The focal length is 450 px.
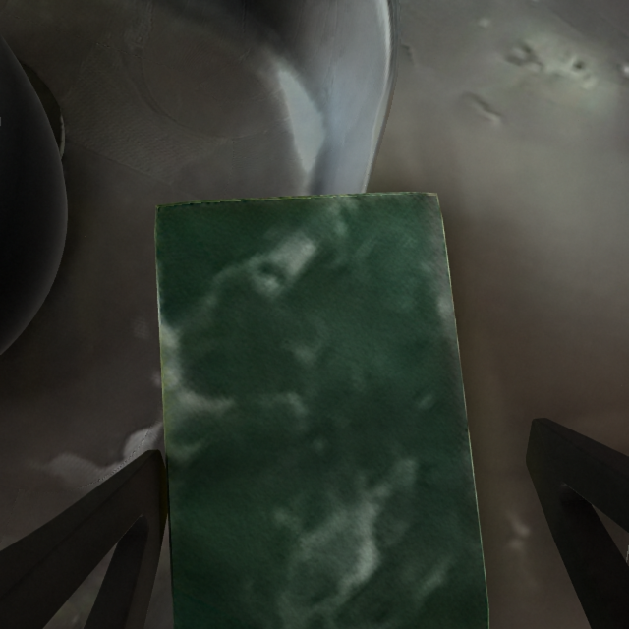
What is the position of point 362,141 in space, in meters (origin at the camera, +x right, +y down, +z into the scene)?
(0.019, -0.068, 0.176)

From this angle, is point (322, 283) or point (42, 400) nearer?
point (322, 283)

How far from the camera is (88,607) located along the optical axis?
0.196 metres

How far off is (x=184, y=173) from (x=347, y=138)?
89mm

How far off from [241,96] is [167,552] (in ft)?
0.759

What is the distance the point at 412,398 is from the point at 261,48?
0.215 m

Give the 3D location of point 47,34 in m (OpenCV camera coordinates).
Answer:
(-0.139, -0.146, 0.234)

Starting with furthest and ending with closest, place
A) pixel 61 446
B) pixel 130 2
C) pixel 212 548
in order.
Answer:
1. pixel 130 2
2. pixel 61 446
3. pixel 212 548

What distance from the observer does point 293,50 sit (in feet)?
0.775

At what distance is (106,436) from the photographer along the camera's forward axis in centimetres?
21.7

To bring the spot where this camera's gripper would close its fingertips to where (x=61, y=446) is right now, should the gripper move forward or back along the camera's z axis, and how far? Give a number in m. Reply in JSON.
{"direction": "forward", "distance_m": 0.105}

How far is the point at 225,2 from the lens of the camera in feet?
0.784

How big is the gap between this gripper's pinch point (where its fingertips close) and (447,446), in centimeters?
2.6

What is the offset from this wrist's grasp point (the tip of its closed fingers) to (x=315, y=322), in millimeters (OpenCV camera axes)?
(-7, -32, 3)

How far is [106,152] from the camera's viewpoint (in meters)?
0.234

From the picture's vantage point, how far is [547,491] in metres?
0.099

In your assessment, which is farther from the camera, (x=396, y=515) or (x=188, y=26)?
(x=188, y=26)

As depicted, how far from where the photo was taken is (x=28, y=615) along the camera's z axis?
0.063 metres

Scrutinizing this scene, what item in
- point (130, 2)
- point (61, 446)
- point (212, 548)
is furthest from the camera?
point (130, 2)

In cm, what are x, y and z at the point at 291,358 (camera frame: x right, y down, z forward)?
(-0.6, 1.1, 11.0)

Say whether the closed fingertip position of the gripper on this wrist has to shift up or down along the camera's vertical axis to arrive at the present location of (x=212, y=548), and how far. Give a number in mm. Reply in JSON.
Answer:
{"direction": "down", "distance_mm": 20}

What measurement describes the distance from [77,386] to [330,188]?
157 mm

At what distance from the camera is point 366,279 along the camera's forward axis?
4.51 inches

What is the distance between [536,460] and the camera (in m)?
0.103

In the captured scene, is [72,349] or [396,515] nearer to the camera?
[396,515]

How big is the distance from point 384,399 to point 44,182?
0.147 meters
